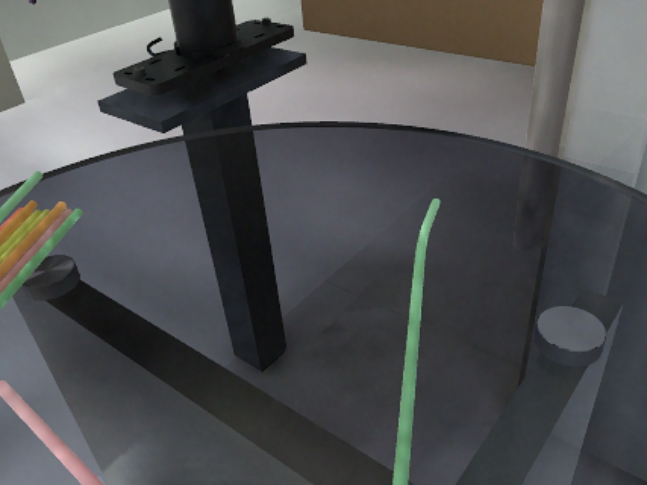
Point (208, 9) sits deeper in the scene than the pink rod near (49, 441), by 299 mm.
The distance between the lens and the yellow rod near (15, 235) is 406 mm.
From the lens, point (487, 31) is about 1776 mm away.
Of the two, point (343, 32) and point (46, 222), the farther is point (343, 32).
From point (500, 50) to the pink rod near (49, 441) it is 1781 mm.
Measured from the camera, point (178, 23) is 576 mm away.
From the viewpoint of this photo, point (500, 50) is 1780 mm away.
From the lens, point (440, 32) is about 1875 mm away.
